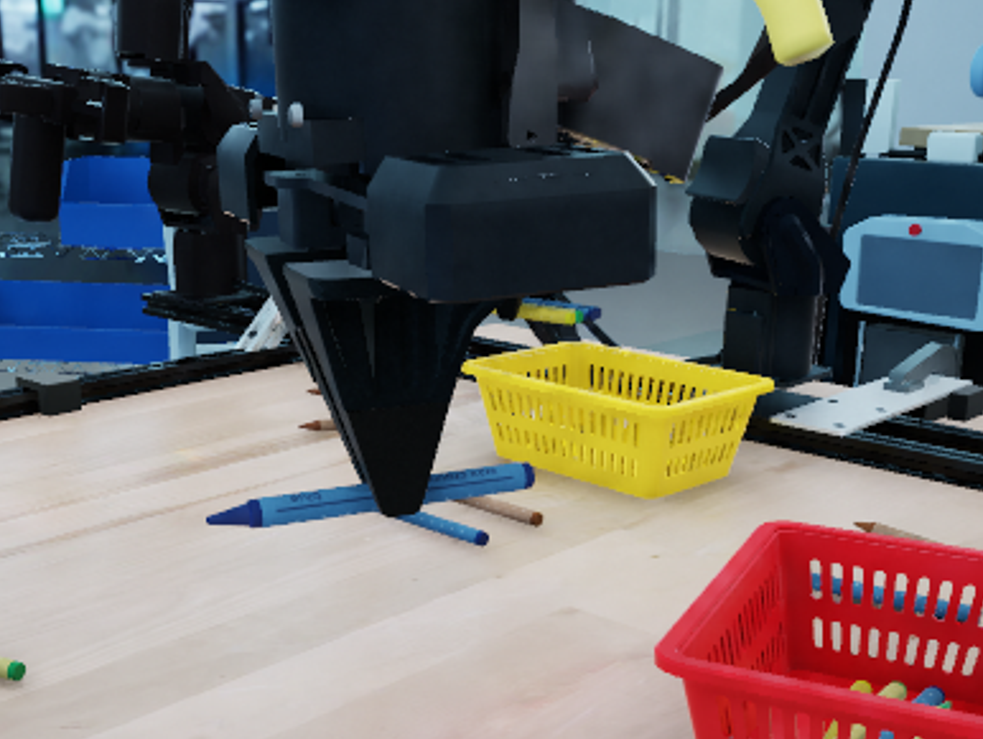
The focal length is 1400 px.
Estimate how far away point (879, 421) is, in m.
0.902
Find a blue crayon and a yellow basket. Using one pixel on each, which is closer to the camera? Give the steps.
Blue crayon: at (281, 510), depth: about 36.4 cm
Yellow basket: at (643, 447), depth: about 77.5 cm
Compare the depths: 36.4 < 77.5
Closer: blue crayon
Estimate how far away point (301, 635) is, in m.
0.601
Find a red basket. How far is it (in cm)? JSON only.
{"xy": [744, 694], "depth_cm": 43.9}
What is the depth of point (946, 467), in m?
0.828
